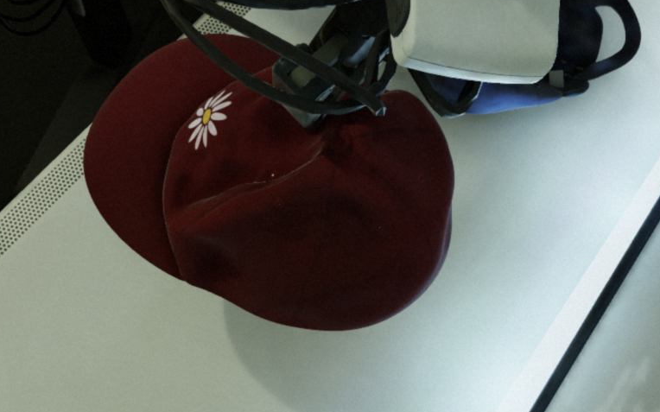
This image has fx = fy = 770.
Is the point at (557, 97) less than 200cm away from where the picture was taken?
yes
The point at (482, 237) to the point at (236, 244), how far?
28.7cm
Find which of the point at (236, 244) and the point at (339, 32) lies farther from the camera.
the point at (236, 244)
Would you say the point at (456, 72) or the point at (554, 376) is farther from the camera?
the point at (554, 376)
